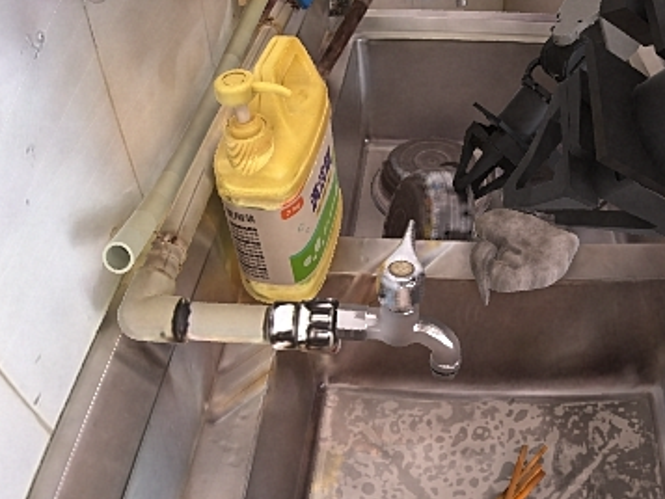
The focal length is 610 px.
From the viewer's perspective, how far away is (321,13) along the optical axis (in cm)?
91.6

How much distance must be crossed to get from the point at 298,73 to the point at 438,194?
0.904 feet

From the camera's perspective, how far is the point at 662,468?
0.64 meters

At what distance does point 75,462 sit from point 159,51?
32.4 centimetres

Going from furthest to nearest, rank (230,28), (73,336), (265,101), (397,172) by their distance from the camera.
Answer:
(397,172) → (230,28) → (265,101) → (73,336)

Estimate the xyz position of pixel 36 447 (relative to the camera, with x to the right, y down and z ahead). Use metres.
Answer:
(-0.183, 0.130, 0.338)

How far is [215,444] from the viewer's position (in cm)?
49.3

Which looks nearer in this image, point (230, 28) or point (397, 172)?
point (230, 28)

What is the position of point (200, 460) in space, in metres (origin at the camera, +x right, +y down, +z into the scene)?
(-0.110, 0.180, 0.484)

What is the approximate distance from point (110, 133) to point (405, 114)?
28.18 inches

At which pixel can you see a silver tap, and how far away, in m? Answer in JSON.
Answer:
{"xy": [377, 319], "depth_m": 0.365}

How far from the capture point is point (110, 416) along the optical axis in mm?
381

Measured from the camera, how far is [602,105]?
0.24 metres

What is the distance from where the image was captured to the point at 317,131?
49.4cm

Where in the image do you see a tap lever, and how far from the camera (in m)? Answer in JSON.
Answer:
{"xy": [401, 278], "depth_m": 0.339}

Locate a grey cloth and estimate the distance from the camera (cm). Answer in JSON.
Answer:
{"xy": [520, 250], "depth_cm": 57.1}

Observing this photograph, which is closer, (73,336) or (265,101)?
(73,336)

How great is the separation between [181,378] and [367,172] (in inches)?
25.90

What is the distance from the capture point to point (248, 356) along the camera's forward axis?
0.55 metres

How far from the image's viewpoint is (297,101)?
503 mm
